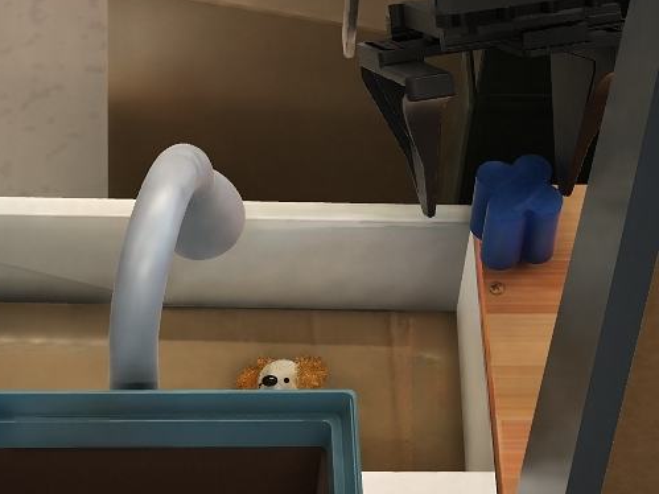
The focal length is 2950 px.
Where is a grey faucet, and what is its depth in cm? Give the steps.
Pixel: (177, 202)
Endpoints: (108, 376), (212, 167)
Apparent size = √((212 - 108)² + (376 - 167)²) = 233 px
True size ≈ 9.4 cm
Depth = focal length · true size / apparent size = 2950 · 9.4 / 233 = 119.0 cm
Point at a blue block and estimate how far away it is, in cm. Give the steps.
Pixel: (515, 231)
Endpoints: (507, 164), (524, 261)
Apparent size = √((524 - 507)² + (261 - 164)²) = 98 px
True size ≈ 4.9 cm
Depth = focal length · true size / apparent size = 2950 · 4.9 / 98 = 147.5 cm
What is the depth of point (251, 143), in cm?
199.8
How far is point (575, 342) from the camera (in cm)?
109.7
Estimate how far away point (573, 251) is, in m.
1.106
